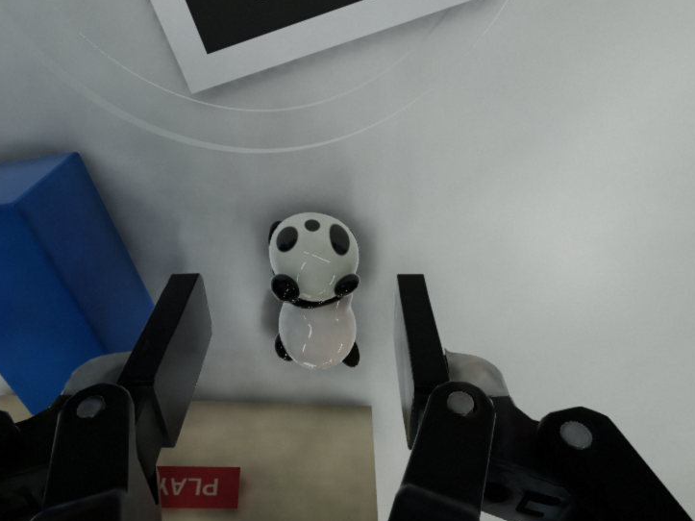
Prompt: point (344, 469) or point (123, 338) nearer to camera
A: point (123, 338)
B: point (344, 469)
Response: A

Prompt: how far away is the toy panda at (299, 248) from the camera in this shot
A: 18.7 inches
B: 4.7 inches
C: 11.8 inches
D: 7.4 inches
Response: B

Prompt: Estimate the camera's range to point (463, 73).
A: 8.8 inches
B: 4.4 inches
Response: B

Prompt: Checking: how far is point (165, 386) from my camera right now?
A: 6.6 inches
B: 1.4 inches
C: 4.0 inches
D: 2.4 inches
Response: C

Prompt: What distance separates point (333, 393) from the camera?
A: 10.0 inches
B: 6.8 inches
Response: B

Prompt: Given 7.8 inches, is point (665, 136) nearer the camera than that?
A: No
B: Yes
Response: B

Prompt: I want to know how far point (320, 289) is from the camera.
A: 1.2 inches
B: 2.4 inches
C: 4.7 inches
Response: C

